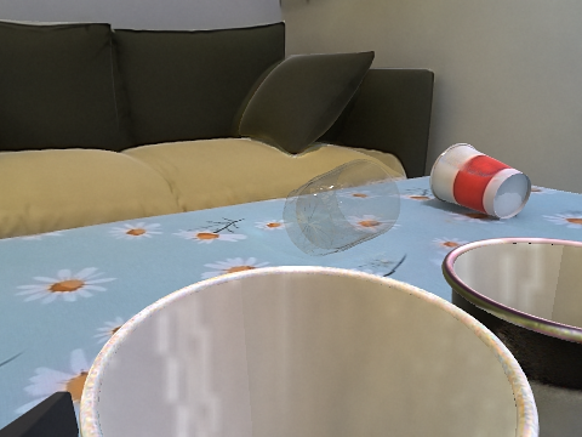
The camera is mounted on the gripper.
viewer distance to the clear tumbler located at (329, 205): 15.1 inches
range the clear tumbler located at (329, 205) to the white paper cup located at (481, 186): 9.2 inches
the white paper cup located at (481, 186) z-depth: 20.7 inches
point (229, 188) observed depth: 37.1 inches
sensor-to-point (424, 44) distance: 46.9 inches
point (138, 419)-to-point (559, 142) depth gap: 34.0 inches
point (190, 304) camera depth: 4.3 inches
